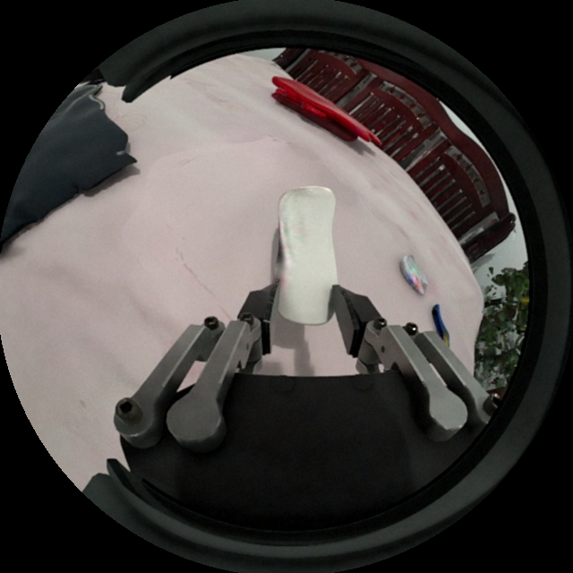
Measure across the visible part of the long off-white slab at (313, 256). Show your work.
True span ~ 4.4 cm
Endpoints: (277, 256), (334, 256)
Span in the image = 334 - 277 = 57 px
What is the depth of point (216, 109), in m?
0.32
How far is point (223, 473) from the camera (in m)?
0.02
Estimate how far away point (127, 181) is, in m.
0.18
